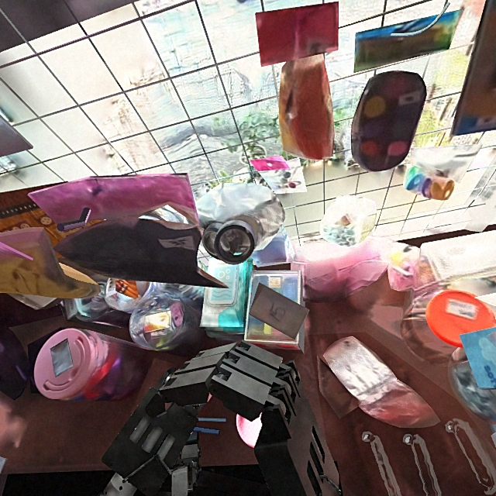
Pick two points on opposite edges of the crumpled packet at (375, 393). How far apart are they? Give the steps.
Real span: about 9.1 cm
Edge pixels: (361, 408), (393, 374)
Span in pixels = sqrt((393 - 361)^2 + (408 - 374)^2) = 47 px
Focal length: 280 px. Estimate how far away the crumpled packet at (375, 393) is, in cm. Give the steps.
Distance = focal length * real span / span in pixels = 280 * 9.1 / 47 = 54.2 cm
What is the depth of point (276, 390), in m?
0.287
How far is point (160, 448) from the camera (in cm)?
46.6
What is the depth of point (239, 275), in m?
0.605
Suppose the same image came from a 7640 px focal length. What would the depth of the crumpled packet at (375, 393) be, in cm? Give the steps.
Distance = focal length * real span / span in pixels = 7640 * 9.1 / 47 = 1479.2 cm
